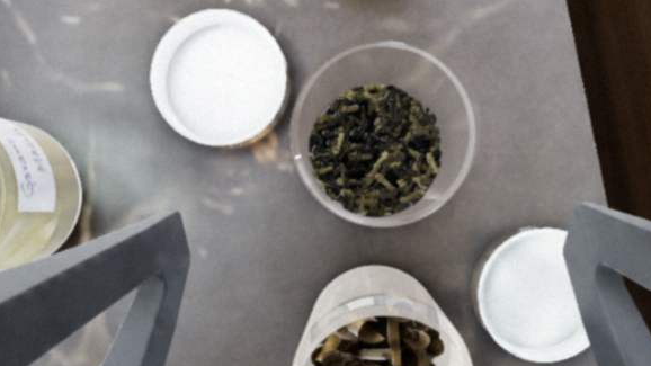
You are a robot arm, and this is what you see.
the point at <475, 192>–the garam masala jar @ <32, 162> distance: 24.3 cm.
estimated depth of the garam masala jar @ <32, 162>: 25.7 cm.
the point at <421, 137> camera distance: 27.7 cm.
